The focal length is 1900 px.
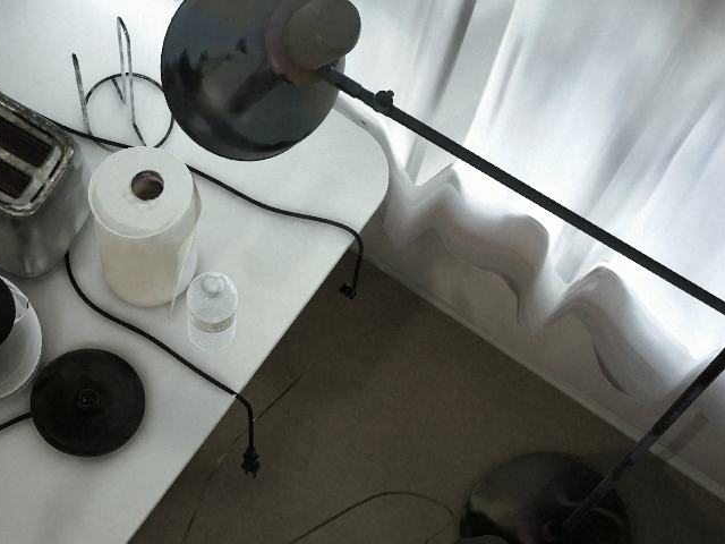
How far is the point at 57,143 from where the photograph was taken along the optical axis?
7.841 feet

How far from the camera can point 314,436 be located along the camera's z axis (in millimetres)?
3245

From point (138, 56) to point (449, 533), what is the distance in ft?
3.432

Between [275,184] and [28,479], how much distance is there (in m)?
0.518

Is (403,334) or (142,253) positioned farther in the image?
(403,334)

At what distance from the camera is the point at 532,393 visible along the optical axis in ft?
10.835

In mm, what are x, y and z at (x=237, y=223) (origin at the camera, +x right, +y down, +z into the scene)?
(-169, -65, 2565)

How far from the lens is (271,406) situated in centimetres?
325.1

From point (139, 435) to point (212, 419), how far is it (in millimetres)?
96

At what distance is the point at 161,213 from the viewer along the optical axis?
226.5 cm

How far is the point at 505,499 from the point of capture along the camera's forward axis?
3.213 metres

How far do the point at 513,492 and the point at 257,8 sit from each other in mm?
1431

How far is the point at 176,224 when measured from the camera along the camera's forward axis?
226.9cm

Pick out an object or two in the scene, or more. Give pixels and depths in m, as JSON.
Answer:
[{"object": "white paper towel roll", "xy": [159, 266], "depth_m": 2.389}, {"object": "water bottle", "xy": [213, 333], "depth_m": 2.419}, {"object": "desk lamp", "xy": [256, 93], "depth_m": 1.995}]

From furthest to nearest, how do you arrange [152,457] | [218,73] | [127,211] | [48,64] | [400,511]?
[400,511] → [48,64] → [152,457] → [127,211] → [218,73]

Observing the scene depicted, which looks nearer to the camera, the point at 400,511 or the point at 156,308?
the point at 156,308

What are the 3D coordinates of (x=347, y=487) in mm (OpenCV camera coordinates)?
(-26, 366, 3222)

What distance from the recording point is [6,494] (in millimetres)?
2423
